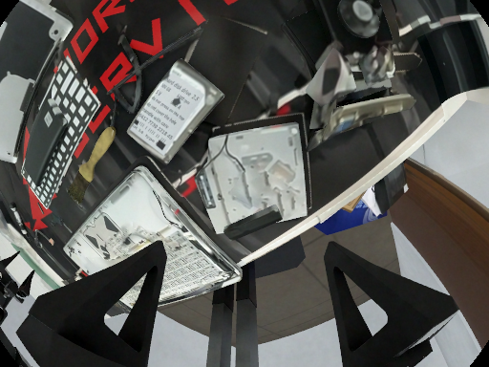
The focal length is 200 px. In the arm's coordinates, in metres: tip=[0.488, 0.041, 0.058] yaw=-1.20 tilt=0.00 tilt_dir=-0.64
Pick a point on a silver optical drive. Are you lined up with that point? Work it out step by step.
Silver optical drive: pixel (232, 173)
Going straight down, the gripper lands at: (244, 165)
Gap right in the picture: about -0.015 m
Gap up in the picture: about -0.010 m
Picture right, in the arm's axes = (cos(yaw), sin(yaw)) = (cos(-1.20), sin(-1.20)) = (0.362, -0.932)
Picture up, in the arm's axes = (-sin(yaw), cos(yaw)) = (0.932, 0.362)
Move = gap right * picture right + gap up * picture up = -0.015 * (0.362, -0.932) + (-0.010) * (0.932, 0.362) = (-0.015, 0.010) m
Goal = tip + move = (0.488, 0.041) + (-0.015, 0.010) = (0.473, 0.051) m
Length of the move = sqrt((-0.015)^2 + 0.010^2) = 0.018 m
Lined up (within 0.02 m)? 0.018 < 0.02, so yes
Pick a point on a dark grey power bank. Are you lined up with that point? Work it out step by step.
Dark grey power bank: pixel (46, 148)
Going straight down, the gripper lands at: (244, 165)
Gap right in the picture: about -0.321 m
Gap up in the picture: about 0.038 m
Picture right, in the arm's axes = (cos(yaw), sin(yaw)) = (cos(-1.20), sin(-1.20)) = (0.362, -0.932)
Picture up, in the arm's axes = (-sin(yaw), cos(yaw)) = (0.932, 0.362)
Move = gap right * picture right + gap up * picture up = -0.321 * (0.362, -0.932) + 0.038 * (0.932, 0.362) = (-0.081, 0.313) m
Goal = tip + move = (0.488, 0.041) + (-0.081, 0.313) = (0.407, 0.354) m
Length of the move = sqrt((-0.081)^2 + 0.313^2) = 0.323 m
Lined up (within 0.02 m)? 0.323 >= 0.02, so no
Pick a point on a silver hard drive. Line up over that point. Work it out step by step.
Silver hard drive: pixel (176, 99)
Going straight down, the gripper lands at: (244, 165)
Gap right in the picture: about -0.076 m
Gap up in the picture: about 0.077 m
Picture right, in the arm's axes = (cos(yaw), sin(yaw)) = (cos(-1.20), sin(-1.20)) = (0.362, -0.932)
Picture up, in the arm's axes = (-sin(yaw), cos(yaw)) = (0.932, 0.362)
Move = gap right * picture right + gap up * picture up = -0.076 * (0.362, -0.932) + 0.077 * (0.932, 0.362) = (0.044, 0.099) m
Goal = tip + move = (0.488, 0.041) + (0.044, 0.099) = (0.532, 0.140) m
Length of the move = sqrt(0.044^2 + 0.099^2) = 0.108 m
Already lined up (within 0.02 m)? 0.108 >= 0.02, so no
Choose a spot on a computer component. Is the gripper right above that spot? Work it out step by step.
Computer component: pixel (371, 55)
Going straight down, the gripper lands at: (244, 165)
Gap right in the picture: about 0.124 m
Gap up in the picture: about 0.135 m
Picture right, in the arm's axes = (cos(yaw), sin(yaw)) = (cos(-1.20), sin(-1.20)) = (0.362, -0.932)
Picture up, in the arm's axes = (-sin(yaw), cos(yaw)) = (0.932, 0.362)
Move = gap right * picture right + gap up * picture up = 0.124 * (0.362, -0.932) + 0.135 * (0.932, 0.362) = (0.171, -0.067) m
Goal = tip + move = (0.488, 0.041) + (0.171, -0.067) = (0.659, -0.026) m
Length of the move = sqrt(0.171^2 + (-0.067)^2) = 0.184 m
Lined up (within 0.02 m)? 0.184 >= 0.02, so no
